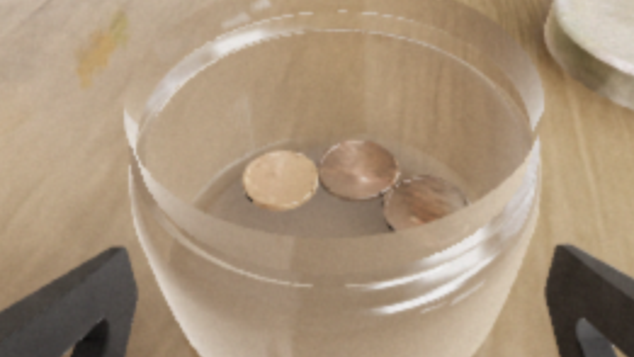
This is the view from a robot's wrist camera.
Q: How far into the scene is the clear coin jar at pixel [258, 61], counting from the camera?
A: Along the camera's viewing axis, the clear coin jar at pixel [258, 61] is 149mm out.
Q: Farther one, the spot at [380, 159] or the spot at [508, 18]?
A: In this photo, of the spot at [380, 159] and the spot at [508, 18], the more distant one is the spot at [508, 18].
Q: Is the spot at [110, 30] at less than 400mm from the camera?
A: Yep
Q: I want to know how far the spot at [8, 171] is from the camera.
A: In camera coordinates, the spot at [8, 171] has a depth of 172mm.
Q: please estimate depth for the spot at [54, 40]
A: In this image, the depth of the spot at [54, 40] is roughly 223mm.
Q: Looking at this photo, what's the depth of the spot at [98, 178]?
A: The distance between the lens and the spot at [98, 178] is 168mm.
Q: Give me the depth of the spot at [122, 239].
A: From the lens, the spot at [122, 239] is about 152mm away.
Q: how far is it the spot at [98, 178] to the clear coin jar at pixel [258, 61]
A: Straight-line distance, the spot at [98, 178] to the clear coin jar at pixel [258, 61]: 63mm.
